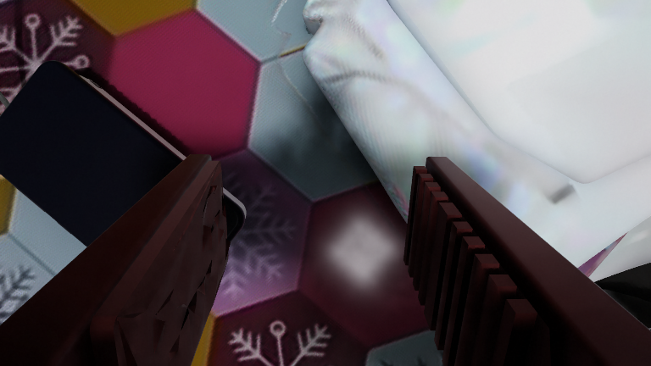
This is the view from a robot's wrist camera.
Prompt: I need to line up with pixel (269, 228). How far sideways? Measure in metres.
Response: 0.030 m left.

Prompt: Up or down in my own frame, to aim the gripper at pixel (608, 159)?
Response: Down.

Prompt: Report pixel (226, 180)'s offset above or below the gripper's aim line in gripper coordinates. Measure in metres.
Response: 0.062 m down.

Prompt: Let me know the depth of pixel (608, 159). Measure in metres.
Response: Approx. 0.208 m.

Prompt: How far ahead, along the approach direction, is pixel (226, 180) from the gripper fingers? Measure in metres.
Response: Approx. 0.176 m.

